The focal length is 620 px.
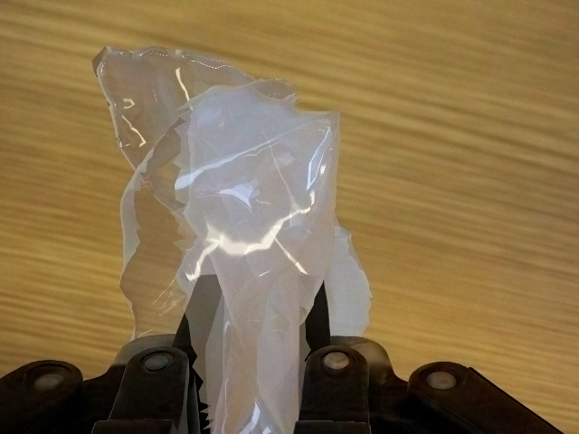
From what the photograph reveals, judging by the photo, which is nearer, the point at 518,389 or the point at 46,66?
the point at 46,66

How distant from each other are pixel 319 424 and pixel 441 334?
135 mm

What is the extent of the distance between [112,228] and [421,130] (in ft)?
0.34

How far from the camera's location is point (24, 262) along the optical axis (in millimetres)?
212

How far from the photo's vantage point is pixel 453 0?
0.18m

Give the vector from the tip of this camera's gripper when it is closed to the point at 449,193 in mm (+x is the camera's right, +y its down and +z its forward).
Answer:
(58, -32, 37)

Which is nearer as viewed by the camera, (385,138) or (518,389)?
(385,138)

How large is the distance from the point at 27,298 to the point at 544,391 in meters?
0.19

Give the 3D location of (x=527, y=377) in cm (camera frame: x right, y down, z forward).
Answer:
(8.7, 5.9, 22.4)

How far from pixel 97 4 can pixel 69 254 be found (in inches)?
3.22

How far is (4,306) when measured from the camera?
0.716 feet

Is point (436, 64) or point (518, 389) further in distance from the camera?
point (518, 389)

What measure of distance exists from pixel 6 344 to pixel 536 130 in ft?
0.64

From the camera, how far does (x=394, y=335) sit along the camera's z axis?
0.22 m

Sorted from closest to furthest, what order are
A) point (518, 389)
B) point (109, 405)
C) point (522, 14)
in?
point (109, 405)
point (522, 14)
point (518, 389)

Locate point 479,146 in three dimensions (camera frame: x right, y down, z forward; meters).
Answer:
(0.060, -0.022, 0.193)

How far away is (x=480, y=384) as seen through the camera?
10.7 cm

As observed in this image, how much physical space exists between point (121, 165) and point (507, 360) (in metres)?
0.15

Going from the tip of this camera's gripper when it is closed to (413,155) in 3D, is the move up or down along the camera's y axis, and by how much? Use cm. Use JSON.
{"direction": "up", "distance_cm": 4.3}

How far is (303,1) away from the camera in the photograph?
17.9 centimetres

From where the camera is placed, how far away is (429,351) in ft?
0.72

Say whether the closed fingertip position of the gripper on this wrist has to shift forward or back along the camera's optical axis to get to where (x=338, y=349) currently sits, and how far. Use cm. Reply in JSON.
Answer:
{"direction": "back", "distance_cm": 4.3}

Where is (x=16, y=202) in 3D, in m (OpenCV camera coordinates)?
(-0.089, -0.005, 0.204)

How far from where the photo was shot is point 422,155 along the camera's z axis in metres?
0.20

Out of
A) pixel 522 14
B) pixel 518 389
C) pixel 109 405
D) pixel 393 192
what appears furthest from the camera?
pixel 518 389

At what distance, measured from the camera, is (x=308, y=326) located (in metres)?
0.13

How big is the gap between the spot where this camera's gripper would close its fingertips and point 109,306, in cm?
7.9
